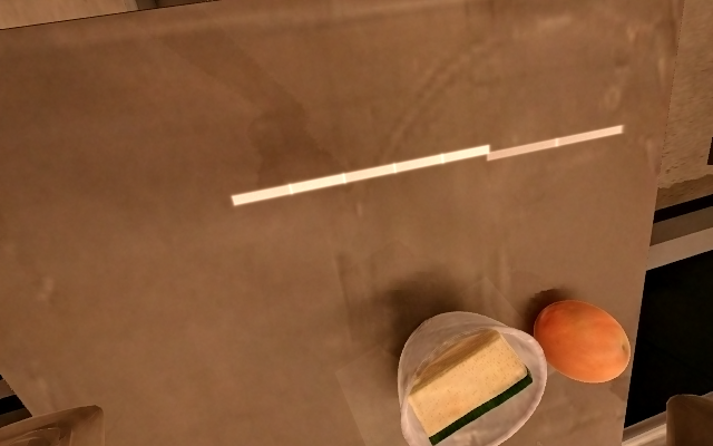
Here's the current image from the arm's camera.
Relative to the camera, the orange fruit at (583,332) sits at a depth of 25.0 cm.
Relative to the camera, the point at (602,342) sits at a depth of 24.3 cm.
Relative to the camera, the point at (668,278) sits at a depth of 91.6 cm.
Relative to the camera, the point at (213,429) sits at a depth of 26.0 cm.
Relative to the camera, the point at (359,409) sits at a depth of 29.0 cm.
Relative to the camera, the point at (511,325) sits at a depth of 30.2 cm.
